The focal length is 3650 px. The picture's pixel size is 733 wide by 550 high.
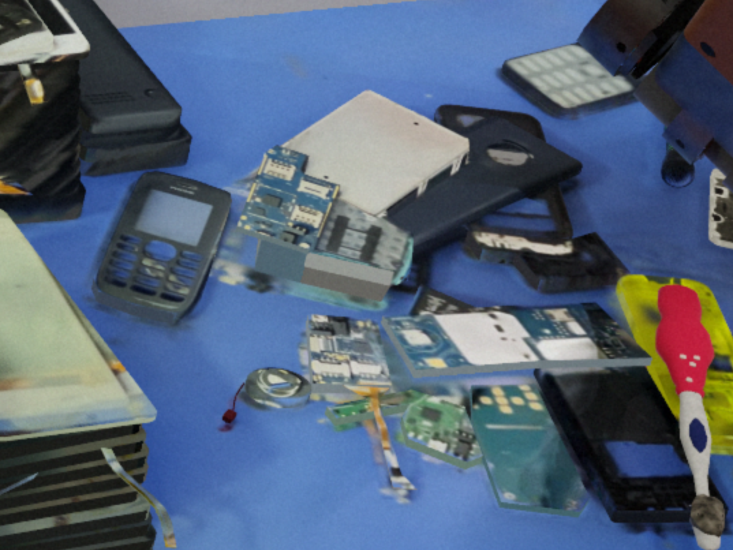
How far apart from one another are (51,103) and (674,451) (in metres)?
0.30

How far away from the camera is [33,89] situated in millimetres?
1510

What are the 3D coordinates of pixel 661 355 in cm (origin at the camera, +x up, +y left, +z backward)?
(-3.4, -12.5, -154.3)

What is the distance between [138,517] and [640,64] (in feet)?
0.84

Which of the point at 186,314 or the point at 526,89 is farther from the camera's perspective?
the point at 526,89

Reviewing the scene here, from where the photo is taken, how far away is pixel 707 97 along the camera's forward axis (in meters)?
1.26

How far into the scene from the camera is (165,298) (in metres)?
1.51

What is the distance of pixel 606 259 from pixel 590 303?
43mm

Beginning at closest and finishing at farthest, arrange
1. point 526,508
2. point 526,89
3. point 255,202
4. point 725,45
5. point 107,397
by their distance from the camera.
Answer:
1. point 725,45
2. point 107,397
3. point 526,508
4. point 255,202
5. point 526,89

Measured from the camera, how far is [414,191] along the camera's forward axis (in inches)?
63.05

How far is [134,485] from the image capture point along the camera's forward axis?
52.31 inches

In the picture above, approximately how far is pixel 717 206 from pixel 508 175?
0.10 meters

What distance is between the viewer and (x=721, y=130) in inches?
49.92

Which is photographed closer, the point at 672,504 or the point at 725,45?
the point at 725,45

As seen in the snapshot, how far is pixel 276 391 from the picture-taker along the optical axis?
57.93 inches

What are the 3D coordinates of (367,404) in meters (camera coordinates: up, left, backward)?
(-0.053, -0.001, -1.480)

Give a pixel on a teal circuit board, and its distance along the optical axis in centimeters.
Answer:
[498,414], 149.7 centimeters

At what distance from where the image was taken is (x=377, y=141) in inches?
64.07

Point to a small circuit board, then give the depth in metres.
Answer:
(335, 359), 1.500 metres
